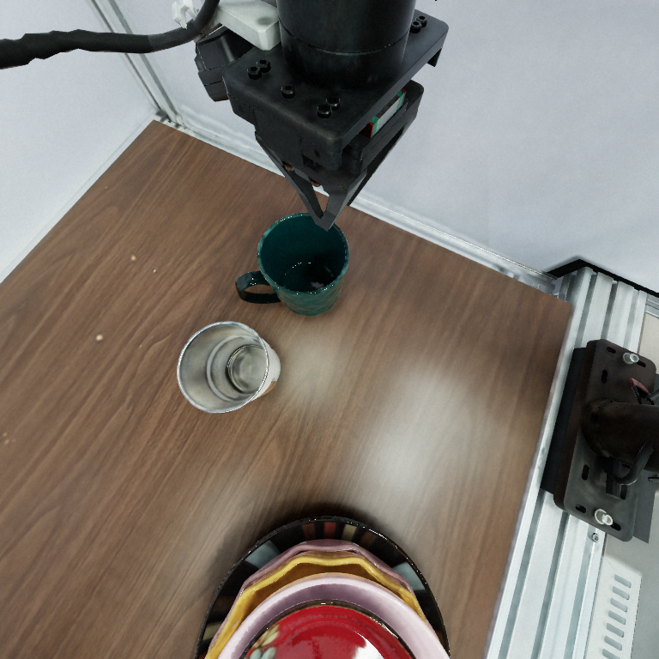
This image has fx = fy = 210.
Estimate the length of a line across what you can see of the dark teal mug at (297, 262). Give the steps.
True size ≈ 8.6 cm
Edge pixels: (257, 252), (344, 275)
Apparent size = √((344 - 257)² + (275 - 252)²) = 90 px
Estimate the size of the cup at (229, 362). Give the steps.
True size ≈ 8.0 cm
Edge pixels: (181, 390), (266, 342)
Apparent size = √((266 - 181)² + (390 - 342)²) = 98 px
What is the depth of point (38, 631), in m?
0.20
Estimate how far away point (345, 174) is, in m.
0.12
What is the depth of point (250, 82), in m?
0.09
